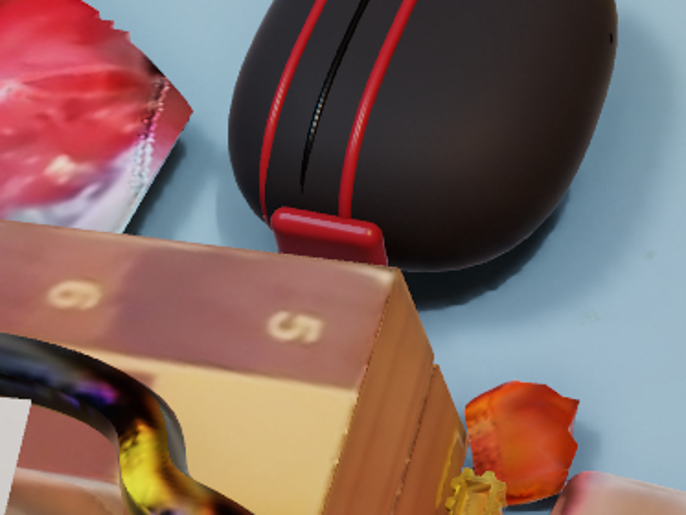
Q1. Quick one: depth of pixel (160, 363)?
A1. Roughly 0.274 meters.

Q2. Quick one: depth of pixel (390, 335)?
A2. Roughly 0.276 meters.

Q3. Quick one: depth of pixel (324, 138)?
A3. Roughly 0.320 meters.

